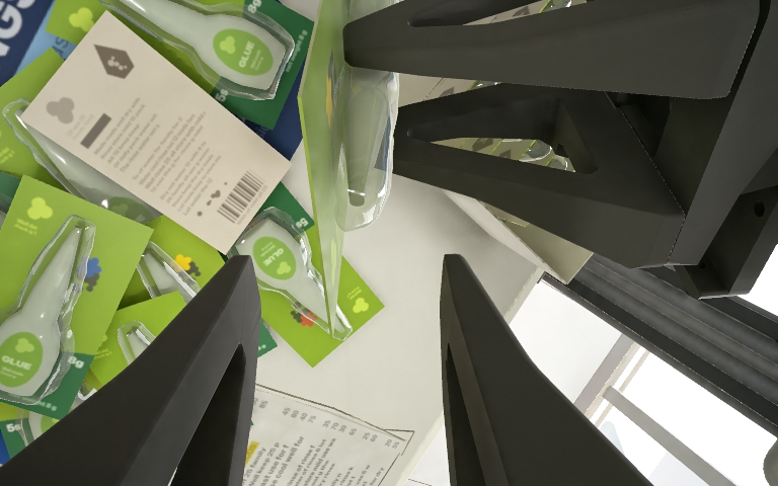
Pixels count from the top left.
Query: After going 3 centimeters forward, am I still short of the spot at pixel (409, 156)? Reply YES or NO.
Result: YES
Query: how far ahead of the gripper tips is the spot at pixel (701, 227) along its axis
Give it in centimetres. Tell me briefly.
Result: Something like 3.3 centimeters.
Query: hmm, the spot at pixel (701, 227)... left of my hand or right? Tell me briefly.
Result: Should be right.
Query: What's the along-axis gap between the gripper tips and the spot at pixel (410, 207), in centimetres? Tell me briefly.
Result: Looks like 22.3 centimeters.
Query: Tell me if the spot at pixel (409, 156) is further right than the fingers. Reply YES or NO.
Result: YES
Query: Quick one: is the spot at pixel (410, 207) leftward of the tool tip? Reply YES or NO.
Result: NO
